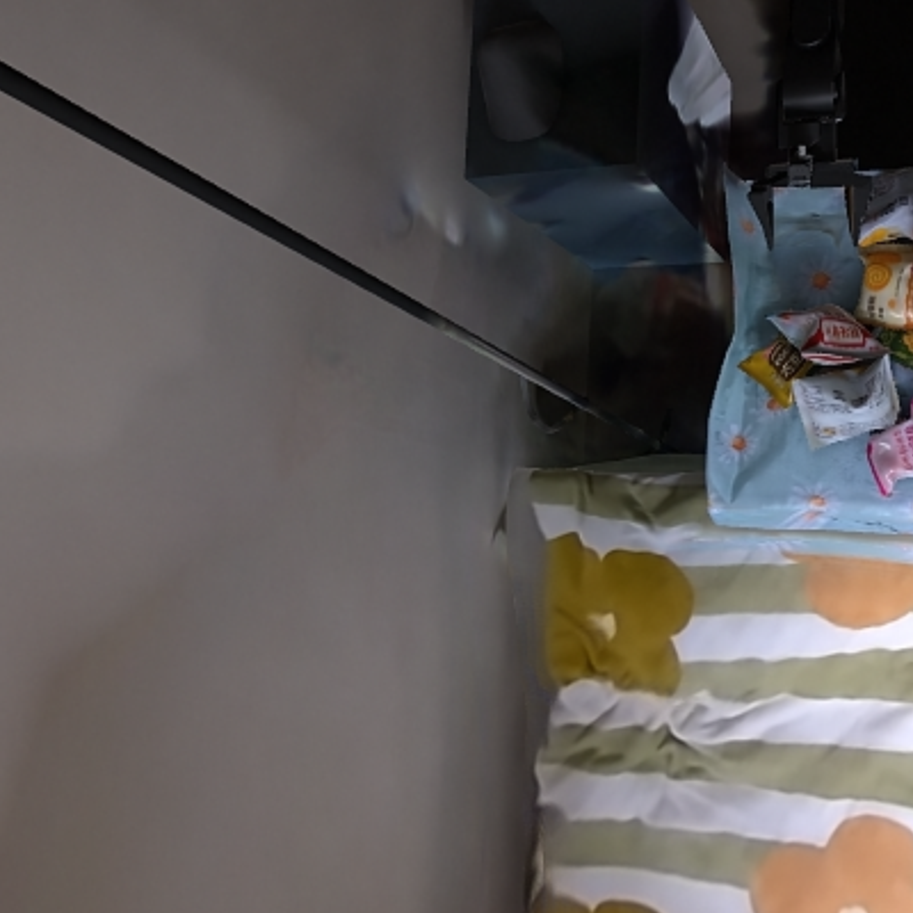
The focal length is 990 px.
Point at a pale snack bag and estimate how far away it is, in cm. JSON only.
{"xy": [870, 396], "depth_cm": 119.5}
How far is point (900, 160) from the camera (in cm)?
176.5
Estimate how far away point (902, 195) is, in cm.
121.0
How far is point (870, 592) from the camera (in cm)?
139.2
